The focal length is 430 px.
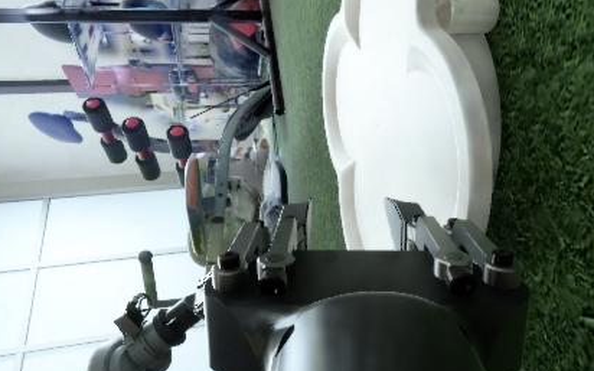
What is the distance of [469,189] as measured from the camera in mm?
301

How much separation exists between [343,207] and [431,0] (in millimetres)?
378

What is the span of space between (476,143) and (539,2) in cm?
13.2

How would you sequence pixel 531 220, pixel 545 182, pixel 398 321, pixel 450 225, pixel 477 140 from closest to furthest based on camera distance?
1. pixel 398 321
2. pixel 450 225
3. pixel 477 140
4. pixel 545 182
5. pixel 531 220

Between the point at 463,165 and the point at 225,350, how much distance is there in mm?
240

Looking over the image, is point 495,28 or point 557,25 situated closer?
point 557,25

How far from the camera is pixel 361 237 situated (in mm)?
643

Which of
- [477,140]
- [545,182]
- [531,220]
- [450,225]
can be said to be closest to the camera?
[450,225]

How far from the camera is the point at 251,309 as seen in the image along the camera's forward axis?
0.11 m

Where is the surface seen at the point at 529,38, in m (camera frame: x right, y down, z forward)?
(0.191, -0.120, 0.334)

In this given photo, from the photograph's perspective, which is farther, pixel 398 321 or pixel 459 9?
pixel 459 9

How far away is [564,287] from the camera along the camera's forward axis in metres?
0.33

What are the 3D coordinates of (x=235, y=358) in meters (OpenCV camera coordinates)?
(-0.016, 0.045, 0.117)

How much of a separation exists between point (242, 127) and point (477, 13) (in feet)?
5.69

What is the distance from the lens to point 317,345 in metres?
0.08

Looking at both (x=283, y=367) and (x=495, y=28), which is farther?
(x=495, y=28)

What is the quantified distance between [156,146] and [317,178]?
95.6 centimetres

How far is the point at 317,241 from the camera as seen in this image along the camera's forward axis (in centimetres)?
128.8

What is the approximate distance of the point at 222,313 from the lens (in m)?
0.12

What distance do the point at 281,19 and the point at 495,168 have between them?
152.3cm

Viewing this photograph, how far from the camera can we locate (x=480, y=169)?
297mm

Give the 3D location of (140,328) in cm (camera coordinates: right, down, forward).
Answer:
(-26.2, 24.1, 76.1)

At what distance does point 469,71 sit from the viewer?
30.9cm
